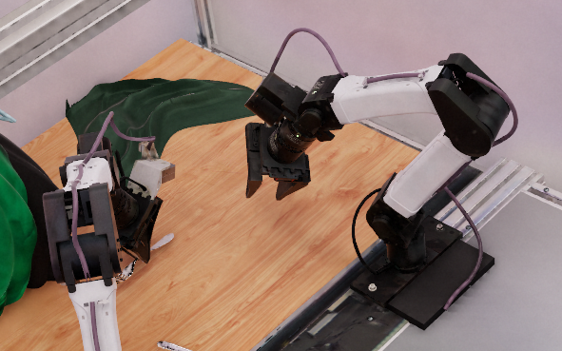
- Distance of the surface at <176, 339> from camera < 130 cm?
[A] No
[B] Yes
- [A]
- I'd like the distance from the camera to the surface at <325, 158>.
[A] 79 cm
[B] 141 cm
[C] 252 cm
- [C]
- How far back from the lens is the surface at <183, 257>?
[A] 133 cm
[B] 237 cm
- [B]
- I'd like the distance from the camera to the surface at <470, 224>.
[A] 230 cm
[B] 110 cm
- [A]
- I'm checking: the surface at <408, 51> further than 500 cm from the camera?
[A] Yes
[B] No
- [B]
- Depth of the surface at <175, 85> from the viewer?
[A] 542 cm
[B] 383 cm
[C] 270 cm
[D] 191 cm
- [C]
- What's the depth to the surface at <197, 160>?
[A] 144 cm
[B] 256 cm
- [B]
- What's the length of the vector from the surface at <470, 224> to the surface at <176, 339>?
[A] 28 cm
[B] 52 cm
- [B]
